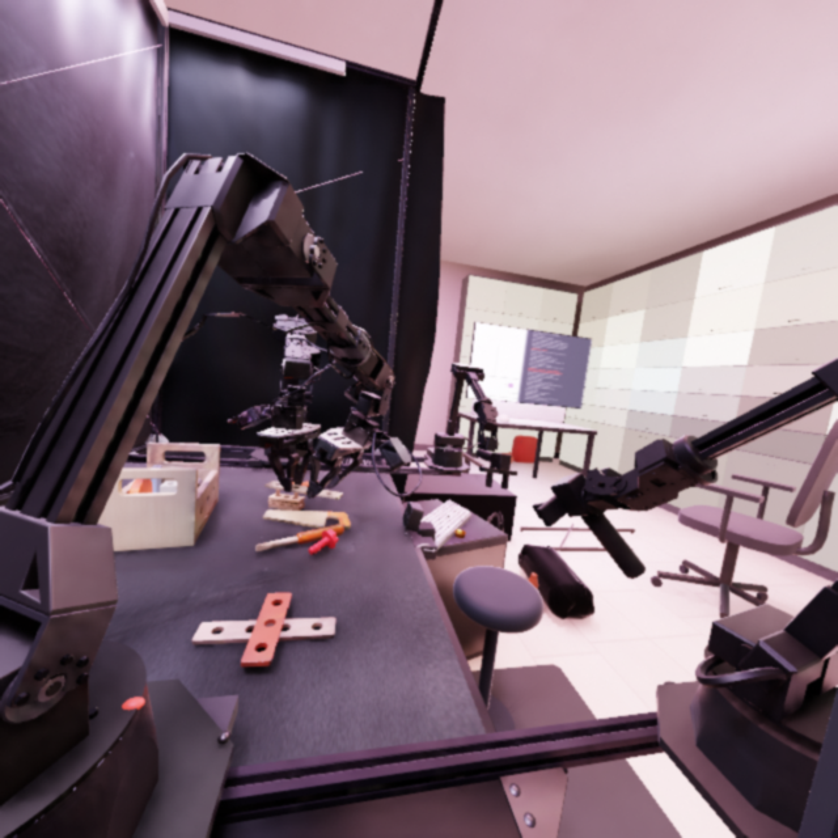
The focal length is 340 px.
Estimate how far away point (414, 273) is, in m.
1.233
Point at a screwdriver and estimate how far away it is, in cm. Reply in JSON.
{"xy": [313, 534], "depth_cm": 60.5}
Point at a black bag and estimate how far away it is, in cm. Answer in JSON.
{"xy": [574, 596], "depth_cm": 159.6}
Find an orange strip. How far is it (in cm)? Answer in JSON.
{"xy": [274, 613], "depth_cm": 40.7}
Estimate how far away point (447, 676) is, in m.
0.359
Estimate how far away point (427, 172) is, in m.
1.201
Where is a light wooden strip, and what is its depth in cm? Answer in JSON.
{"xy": [231, 629], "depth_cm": 38.5}
